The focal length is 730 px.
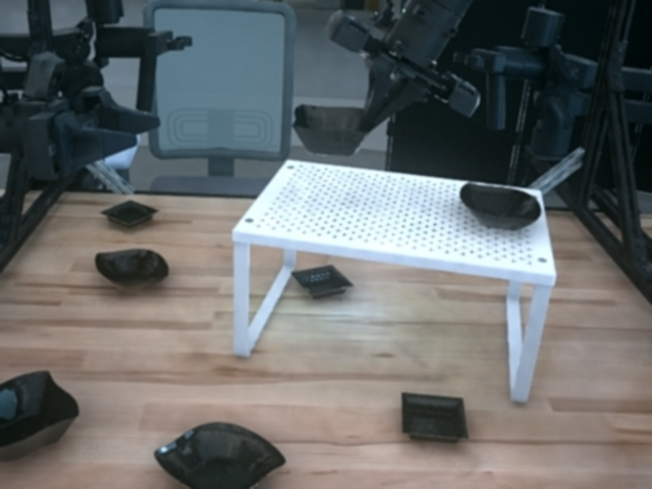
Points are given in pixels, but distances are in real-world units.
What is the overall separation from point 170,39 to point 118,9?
0.106 meters

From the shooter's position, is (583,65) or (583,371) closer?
(583,371)

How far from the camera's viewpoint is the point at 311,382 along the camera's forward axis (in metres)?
0.775

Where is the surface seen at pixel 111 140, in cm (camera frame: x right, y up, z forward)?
(-21.9, 10.7, 75.1)

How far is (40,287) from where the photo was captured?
3.016ft

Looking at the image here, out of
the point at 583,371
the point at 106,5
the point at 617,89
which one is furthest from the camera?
the point at 106,5

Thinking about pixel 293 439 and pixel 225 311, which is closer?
pixel 293 439

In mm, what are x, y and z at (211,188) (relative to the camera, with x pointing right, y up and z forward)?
(-353, 171, 2263)

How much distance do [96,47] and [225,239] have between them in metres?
0.527

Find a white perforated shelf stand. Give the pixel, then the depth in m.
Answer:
(544,259), 0.718 m

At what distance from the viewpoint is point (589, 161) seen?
119.0cm

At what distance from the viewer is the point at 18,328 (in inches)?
32.86

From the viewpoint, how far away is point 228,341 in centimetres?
83.5

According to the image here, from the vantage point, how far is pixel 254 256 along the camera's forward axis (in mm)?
1031

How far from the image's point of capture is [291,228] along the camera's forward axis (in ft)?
2.465

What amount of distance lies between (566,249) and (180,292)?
58.1cm

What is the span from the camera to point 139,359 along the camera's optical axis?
79.5 cm

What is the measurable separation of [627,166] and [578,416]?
47.4cm
